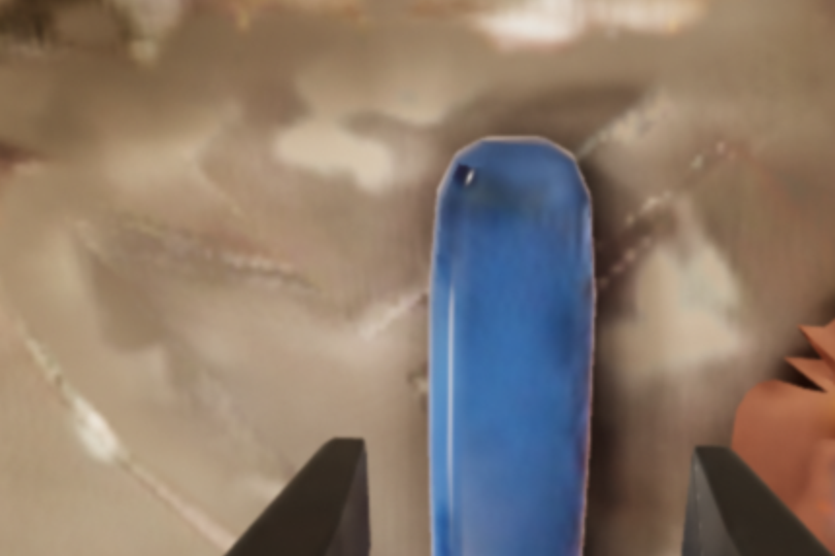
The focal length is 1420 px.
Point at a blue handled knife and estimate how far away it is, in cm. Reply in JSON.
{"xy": [531, 358], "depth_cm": 13.4}
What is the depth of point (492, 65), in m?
0.134
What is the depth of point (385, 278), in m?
0.141
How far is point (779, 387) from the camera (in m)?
0.142
